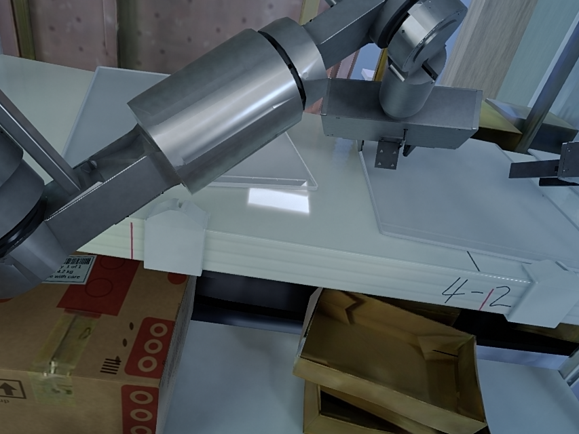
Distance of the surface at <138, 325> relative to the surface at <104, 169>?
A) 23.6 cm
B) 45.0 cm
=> B
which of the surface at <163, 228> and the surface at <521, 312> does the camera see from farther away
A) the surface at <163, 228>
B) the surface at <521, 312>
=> B
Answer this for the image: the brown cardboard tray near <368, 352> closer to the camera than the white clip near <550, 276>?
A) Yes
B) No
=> B
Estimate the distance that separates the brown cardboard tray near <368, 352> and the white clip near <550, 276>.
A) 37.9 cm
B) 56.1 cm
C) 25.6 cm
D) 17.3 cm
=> B
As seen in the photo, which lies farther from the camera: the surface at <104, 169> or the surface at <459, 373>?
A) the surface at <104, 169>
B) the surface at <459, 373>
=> B
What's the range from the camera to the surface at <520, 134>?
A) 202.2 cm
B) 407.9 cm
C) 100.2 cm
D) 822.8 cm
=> C
